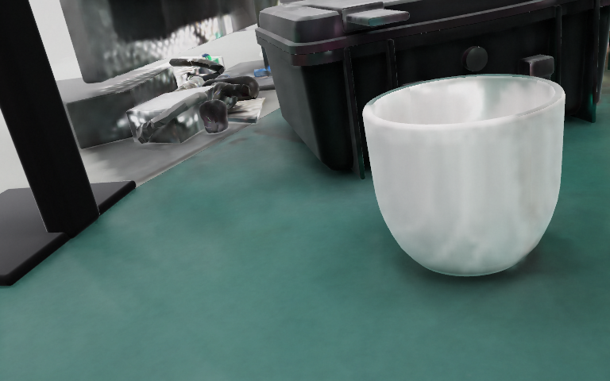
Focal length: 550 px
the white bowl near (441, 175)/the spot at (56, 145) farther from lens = The spot at (56, 145)
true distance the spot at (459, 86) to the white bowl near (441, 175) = 4in
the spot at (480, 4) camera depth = 16in
